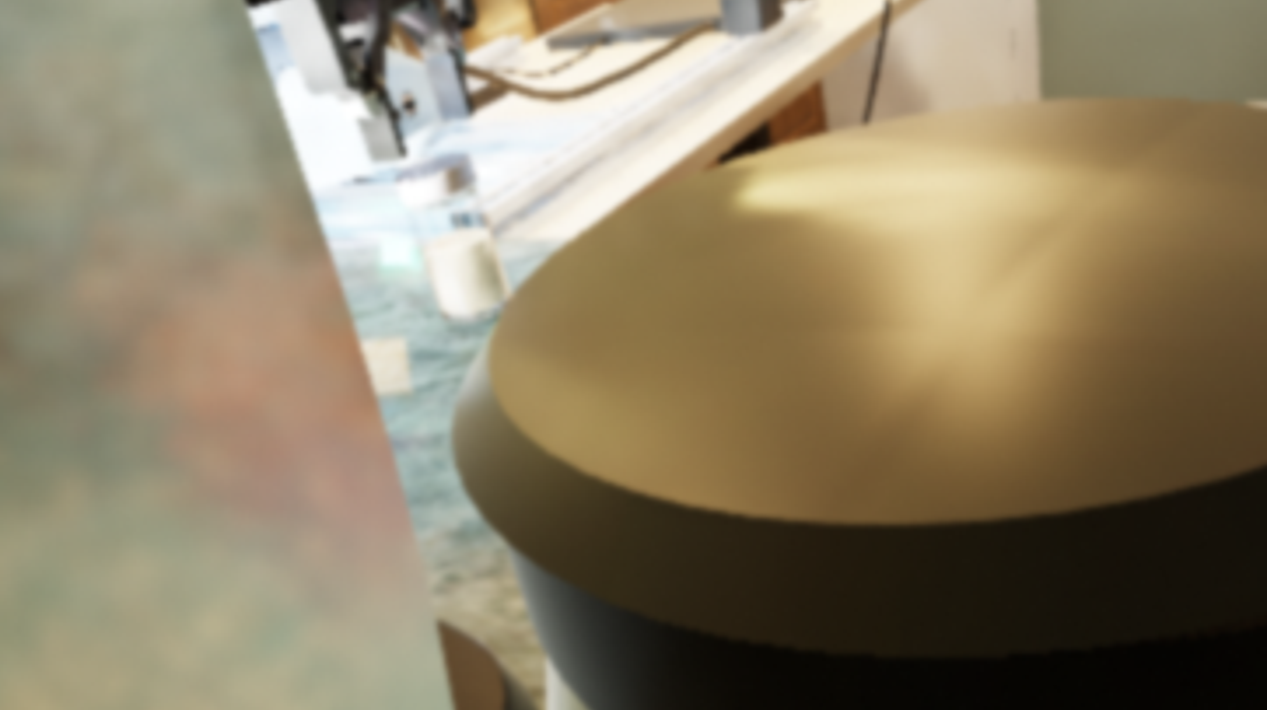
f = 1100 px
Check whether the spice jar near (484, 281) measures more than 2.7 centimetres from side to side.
yes

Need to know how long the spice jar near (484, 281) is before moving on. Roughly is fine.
7 centimetres

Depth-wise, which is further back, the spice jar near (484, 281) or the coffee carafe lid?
the spice jar

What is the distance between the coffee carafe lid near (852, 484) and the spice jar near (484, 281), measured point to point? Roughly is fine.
57 centimetres

